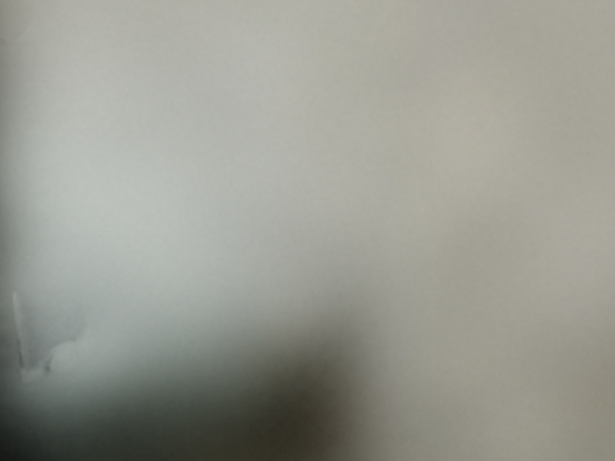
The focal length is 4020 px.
is point 18,272 closer than 1.4 metres to the camera -> no
Tell me how far into the scene point 466,406 sits, measured from the camera. Reply in plain English. -> In this image, the depth of point 466,406 is roughly 3.72 metres.
Estimate how far from the lens point 355,434 is. Reply in plain English. -> The camera sees point 355,434 at a depth of 3.70 metres.
